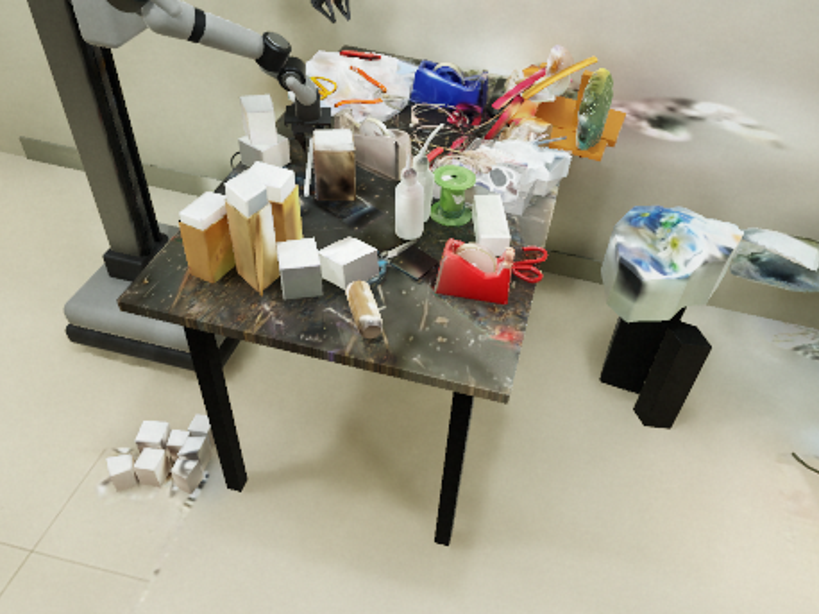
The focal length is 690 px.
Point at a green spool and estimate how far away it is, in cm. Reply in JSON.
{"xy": [442, 212], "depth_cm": 154.4}
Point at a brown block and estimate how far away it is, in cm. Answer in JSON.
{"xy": [329, 154], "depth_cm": 148.3}
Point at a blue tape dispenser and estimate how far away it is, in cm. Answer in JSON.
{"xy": [453, 81], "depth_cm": 190.3}
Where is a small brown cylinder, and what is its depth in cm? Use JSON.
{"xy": [362, 319], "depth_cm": 124.3}
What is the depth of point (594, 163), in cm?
225.8
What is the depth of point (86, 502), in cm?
175.7
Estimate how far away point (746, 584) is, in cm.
176.7
